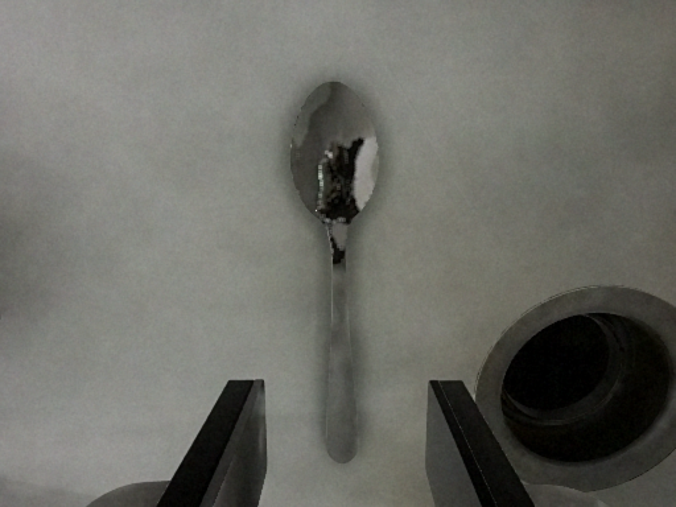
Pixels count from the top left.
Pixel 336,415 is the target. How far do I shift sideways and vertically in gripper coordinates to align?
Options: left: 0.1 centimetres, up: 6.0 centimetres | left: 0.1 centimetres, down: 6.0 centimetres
left: 0.1 centimetres, down: 6.0 centimetres
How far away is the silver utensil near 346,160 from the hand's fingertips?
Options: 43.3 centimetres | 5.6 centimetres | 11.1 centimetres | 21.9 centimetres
11.1 centimetres
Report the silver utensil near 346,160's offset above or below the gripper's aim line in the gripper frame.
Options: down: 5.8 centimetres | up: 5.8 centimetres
up: 5.8 centimetres
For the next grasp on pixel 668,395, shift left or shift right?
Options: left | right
right
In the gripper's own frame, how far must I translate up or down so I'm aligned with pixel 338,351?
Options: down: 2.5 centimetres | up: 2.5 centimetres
down: 2.5 centimetres
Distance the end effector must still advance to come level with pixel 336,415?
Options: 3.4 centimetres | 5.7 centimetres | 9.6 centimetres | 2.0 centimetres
9.6 centimetres
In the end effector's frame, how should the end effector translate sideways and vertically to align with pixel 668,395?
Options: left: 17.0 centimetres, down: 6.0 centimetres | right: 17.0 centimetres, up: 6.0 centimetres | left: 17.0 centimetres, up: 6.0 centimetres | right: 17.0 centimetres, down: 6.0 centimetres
right: 17.0 centimetres, down: 6.0 centimetres
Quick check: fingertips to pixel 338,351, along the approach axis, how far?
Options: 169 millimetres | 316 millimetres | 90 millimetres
90 millimetres
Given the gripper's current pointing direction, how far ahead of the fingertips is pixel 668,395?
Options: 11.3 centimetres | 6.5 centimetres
11.3 centimetres
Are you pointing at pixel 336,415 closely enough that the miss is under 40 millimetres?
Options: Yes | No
No
